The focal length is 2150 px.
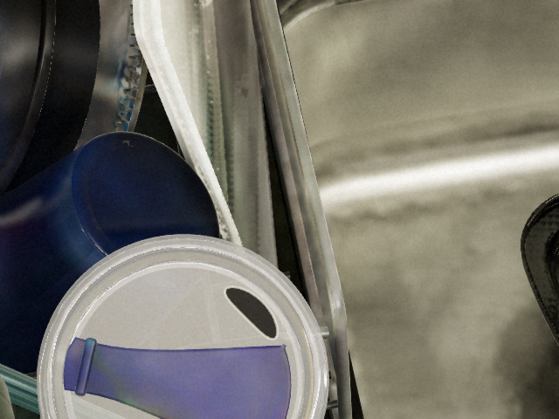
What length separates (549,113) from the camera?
107.5cm

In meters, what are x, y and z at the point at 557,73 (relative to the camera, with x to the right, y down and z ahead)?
(0.136, -0.067, 1.054)

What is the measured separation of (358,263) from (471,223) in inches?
2.40

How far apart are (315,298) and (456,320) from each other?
0.846 feet

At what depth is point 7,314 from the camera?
693 millimetres

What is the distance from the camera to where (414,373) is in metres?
1.02

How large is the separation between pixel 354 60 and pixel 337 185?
78 mm

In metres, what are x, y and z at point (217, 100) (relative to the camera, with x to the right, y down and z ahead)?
(-0.023, -0.041, 0.802)

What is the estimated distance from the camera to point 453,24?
1015mm

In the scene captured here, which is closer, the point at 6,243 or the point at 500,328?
the point at 6,243

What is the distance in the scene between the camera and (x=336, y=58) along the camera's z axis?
1.02 metres

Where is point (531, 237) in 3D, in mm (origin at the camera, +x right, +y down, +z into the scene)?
(118, 13, 1005)

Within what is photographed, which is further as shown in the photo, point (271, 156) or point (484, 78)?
point (484, 78)

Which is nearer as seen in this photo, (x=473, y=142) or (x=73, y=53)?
(x=73, y=53)

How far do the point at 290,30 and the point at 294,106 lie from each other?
0.907 feet

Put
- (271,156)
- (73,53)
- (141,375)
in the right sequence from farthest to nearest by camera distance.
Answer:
1. (271,156)
2. (73,53)
3. (141,375)

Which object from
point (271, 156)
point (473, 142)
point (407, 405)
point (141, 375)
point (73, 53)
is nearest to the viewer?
point (141, 375)

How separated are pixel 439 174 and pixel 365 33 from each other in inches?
4.03

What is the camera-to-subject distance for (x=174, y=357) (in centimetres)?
65.5

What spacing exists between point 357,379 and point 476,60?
0.16 metres

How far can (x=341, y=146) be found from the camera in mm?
1069

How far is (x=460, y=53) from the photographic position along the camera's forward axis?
3.385 feet

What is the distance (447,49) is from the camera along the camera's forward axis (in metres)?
1.03
